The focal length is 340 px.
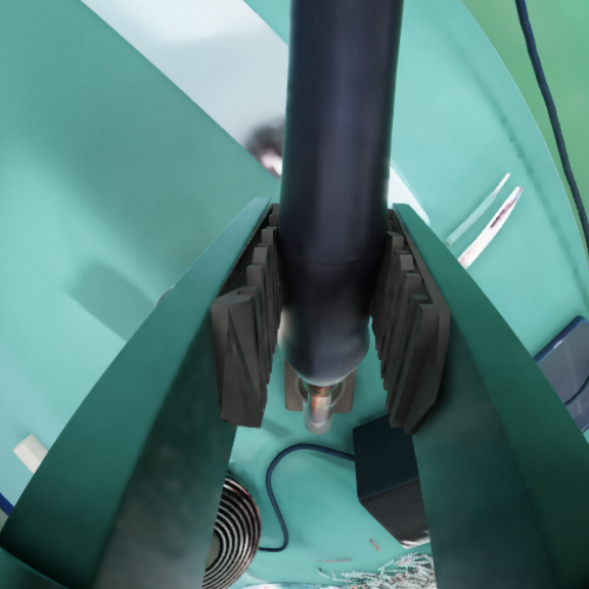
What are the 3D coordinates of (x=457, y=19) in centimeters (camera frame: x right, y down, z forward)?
(12.4, -21.2, 18.0)

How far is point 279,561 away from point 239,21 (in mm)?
673

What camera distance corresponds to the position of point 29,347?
0.33m

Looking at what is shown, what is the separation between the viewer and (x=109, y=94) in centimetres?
22.6

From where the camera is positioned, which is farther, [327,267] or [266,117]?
[266,117]

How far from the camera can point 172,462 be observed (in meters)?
0.03

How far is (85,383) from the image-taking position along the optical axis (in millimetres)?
332

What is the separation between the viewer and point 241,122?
8.84 inches

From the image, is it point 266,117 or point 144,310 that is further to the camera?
point 144,310

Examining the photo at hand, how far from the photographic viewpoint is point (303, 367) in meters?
0.09

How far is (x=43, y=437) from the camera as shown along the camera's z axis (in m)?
0.39

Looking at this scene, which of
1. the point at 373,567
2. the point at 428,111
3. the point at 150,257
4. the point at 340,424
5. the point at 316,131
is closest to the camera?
the point at 316,131

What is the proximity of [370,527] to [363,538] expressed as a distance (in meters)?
0.03

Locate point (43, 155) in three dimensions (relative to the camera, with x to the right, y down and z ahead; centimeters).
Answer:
(-24.8, -12.5, 24.8)

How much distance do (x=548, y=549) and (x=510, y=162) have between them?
281 mm

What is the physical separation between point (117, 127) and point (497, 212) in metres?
0.32

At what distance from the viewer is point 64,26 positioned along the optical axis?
20.2 cm
